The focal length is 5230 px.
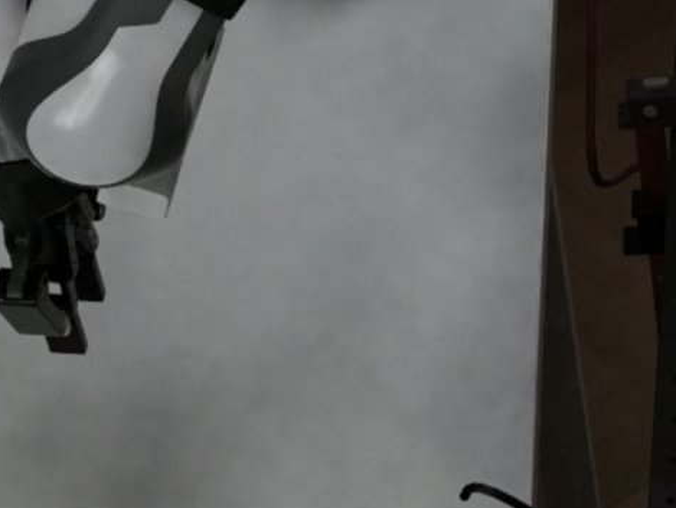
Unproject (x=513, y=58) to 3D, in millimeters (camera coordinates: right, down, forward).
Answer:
(110, -122, 3272)

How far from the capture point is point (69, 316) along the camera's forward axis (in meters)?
2.943

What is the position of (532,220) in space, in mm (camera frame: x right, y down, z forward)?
(118, -21, 3179)

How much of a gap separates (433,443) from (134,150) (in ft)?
1.499

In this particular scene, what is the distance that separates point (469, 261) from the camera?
3162mm

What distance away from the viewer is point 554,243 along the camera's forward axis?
361.2 cm

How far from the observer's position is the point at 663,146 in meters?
3.173

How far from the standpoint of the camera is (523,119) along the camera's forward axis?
323.6cm

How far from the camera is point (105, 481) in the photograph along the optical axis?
10.114 feet

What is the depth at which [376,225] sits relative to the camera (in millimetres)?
3192

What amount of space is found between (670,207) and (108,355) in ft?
1.145

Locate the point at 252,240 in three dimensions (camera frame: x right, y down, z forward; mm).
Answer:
(-52, -8, 3197)

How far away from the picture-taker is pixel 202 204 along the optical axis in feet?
10.571

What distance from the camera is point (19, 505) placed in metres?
3.079
